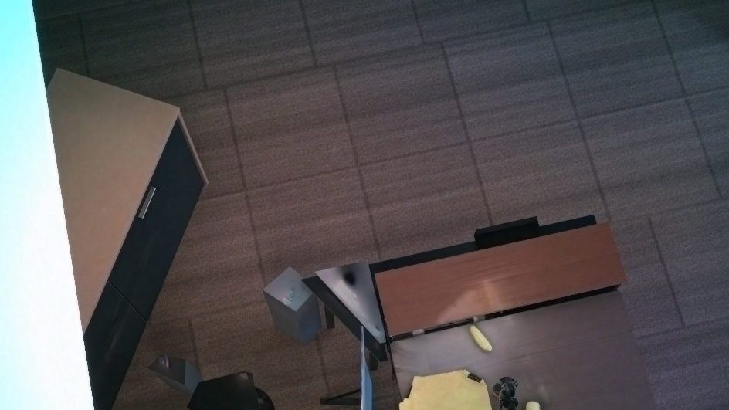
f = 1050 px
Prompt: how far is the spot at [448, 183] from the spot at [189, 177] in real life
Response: 112 cm

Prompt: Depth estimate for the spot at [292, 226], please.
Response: 450 cm

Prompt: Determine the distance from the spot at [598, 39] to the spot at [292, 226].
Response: 164 cm

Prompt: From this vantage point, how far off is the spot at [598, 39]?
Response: 479 cm

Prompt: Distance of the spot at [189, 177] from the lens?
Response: 425 cm

